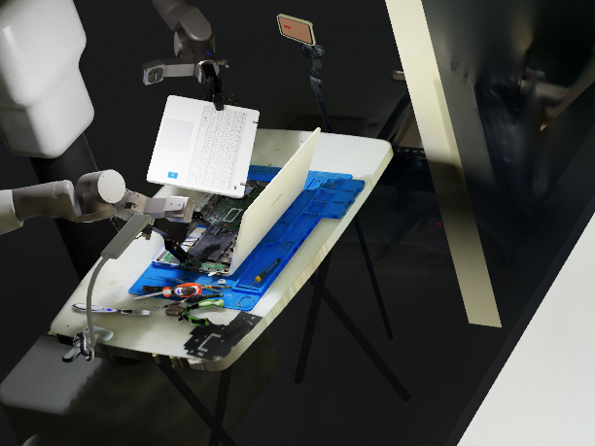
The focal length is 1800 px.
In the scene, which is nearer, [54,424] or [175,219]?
[175,219]

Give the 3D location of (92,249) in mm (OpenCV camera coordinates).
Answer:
(-452, 58, 3983)

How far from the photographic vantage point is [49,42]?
369.5 cm

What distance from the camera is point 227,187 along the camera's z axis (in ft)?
12.052

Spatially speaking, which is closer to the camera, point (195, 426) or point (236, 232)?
point (236, 232)

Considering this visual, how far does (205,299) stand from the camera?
141.45 inches

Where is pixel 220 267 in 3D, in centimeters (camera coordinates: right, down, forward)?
(-15.6, 9.0, 365.0)

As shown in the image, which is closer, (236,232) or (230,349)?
(230,349)

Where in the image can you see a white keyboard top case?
(197, 130)

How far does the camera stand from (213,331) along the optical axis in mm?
3501

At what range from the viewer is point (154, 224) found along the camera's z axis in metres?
3.581

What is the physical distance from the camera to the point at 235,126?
12.575 ft

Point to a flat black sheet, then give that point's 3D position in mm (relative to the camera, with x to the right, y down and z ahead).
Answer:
(218, 350), at (-152, 244, 3450)

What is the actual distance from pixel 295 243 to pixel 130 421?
638 millimetres

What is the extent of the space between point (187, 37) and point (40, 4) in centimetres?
46.8

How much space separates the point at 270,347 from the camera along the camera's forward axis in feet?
14.107

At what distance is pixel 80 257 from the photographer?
400.3 cm

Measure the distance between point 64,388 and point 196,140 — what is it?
75.1 centimetres

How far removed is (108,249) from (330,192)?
2.509 ft
